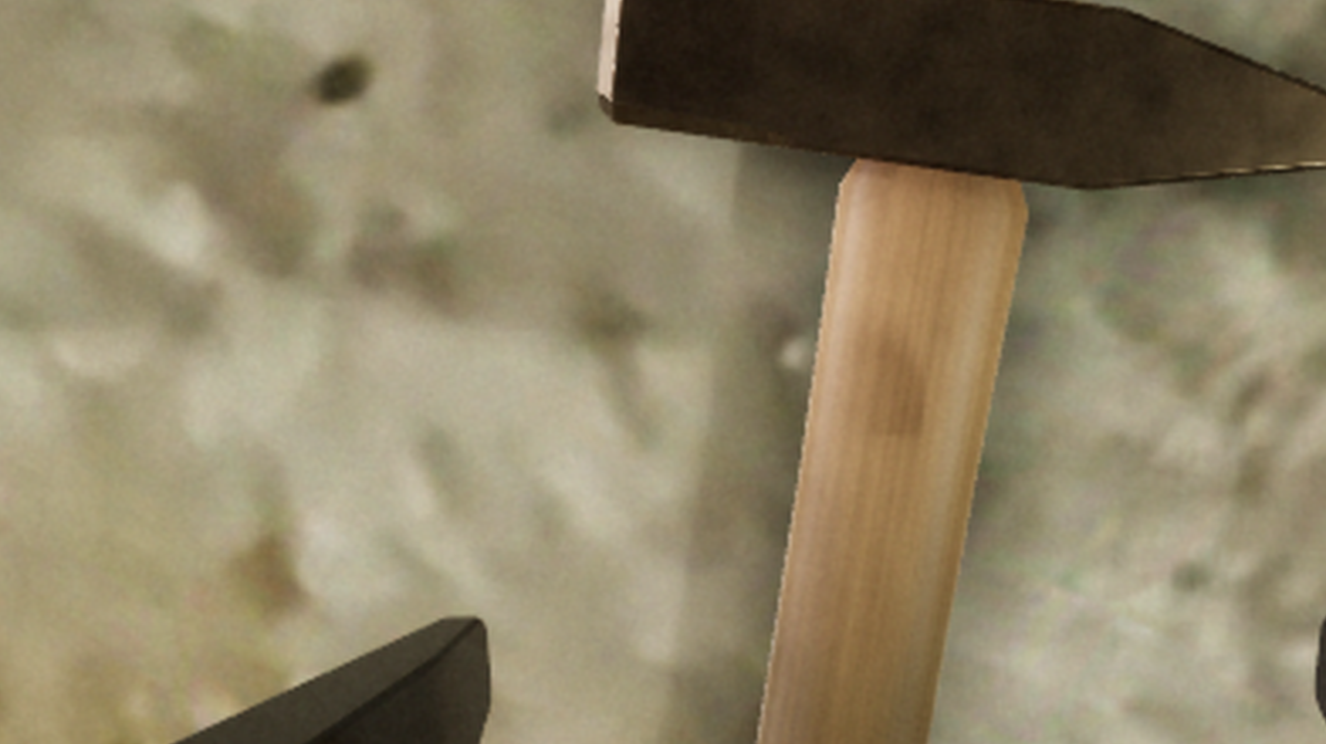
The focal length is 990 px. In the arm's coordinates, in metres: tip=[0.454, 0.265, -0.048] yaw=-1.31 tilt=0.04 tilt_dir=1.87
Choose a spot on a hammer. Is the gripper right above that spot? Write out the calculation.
Hammer: at (952, 82)
Where the gripper would land: (883, 516)
Error right in the picture: about 0.008 m
Error up in the picture: about 0.061 m
Picture right, in the arm's axes = (cos(yaw), sin(yaw)) = (cos(-1.31), sin(-1.31)) = (0.258, -0.966)
Picture up, in the arm's axes = (-sin(yaw), cos(yaw)) = (0.966, 0.258)
Move = error right * picture right + error up * picture up = 0.008 * (0.258, -0.966) + 0.061 * (0.966, 0.258) = (0.061, 0.008) m
New position = tip + move = (0.454, 0.265) + (0.061, 0.008) = (0.515, 0.273) m
Length of the move = sqrt(0.061^2 + 0.008^2) = 0.062 m
Lined up (within 0.02 m)? 0.062 >= 0.02, so no
